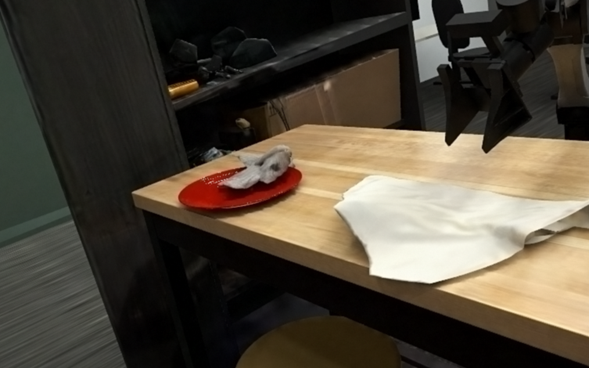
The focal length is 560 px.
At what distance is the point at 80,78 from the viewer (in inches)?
57.54

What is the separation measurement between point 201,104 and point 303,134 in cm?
81.0

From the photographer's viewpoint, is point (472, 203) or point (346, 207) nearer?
point (346, 207)

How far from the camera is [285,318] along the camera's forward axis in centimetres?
245.2

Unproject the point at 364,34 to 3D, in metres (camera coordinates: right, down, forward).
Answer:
(0.273, -0.584, 2.209)

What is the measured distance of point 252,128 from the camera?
209.7 cm

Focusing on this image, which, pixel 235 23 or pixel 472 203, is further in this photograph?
pixel 235 23

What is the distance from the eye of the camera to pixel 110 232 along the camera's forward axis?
1558 mm

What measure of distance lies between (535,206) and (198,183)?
2.304 feet

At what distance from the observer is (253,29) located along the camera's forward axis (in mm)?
2377

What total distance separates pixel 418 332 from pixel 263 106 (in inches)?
54.04

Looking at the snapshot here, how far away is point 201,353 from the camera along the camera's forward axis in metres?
1.469

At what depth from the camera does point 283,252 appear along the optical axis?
927 millimetres

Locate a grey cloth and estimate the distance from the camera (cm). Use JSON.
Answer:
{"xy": [260, 170], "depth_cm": 118.2}

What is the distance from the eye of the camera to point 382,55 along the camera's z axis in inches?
92.84

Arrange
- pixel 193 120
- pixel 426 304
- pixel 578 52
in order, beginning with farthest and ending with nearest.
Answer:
pixel 193 120 → pixel 578 52 → pixel 426 304

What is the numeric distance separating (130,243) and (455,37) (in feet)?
3.645

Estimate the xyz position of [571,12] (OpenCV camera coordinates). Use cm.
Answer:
(51.3, -31.9, 108.0)

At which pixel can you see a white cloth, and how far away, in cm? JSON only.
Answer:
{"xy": [407, 247], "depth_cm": 78.0}
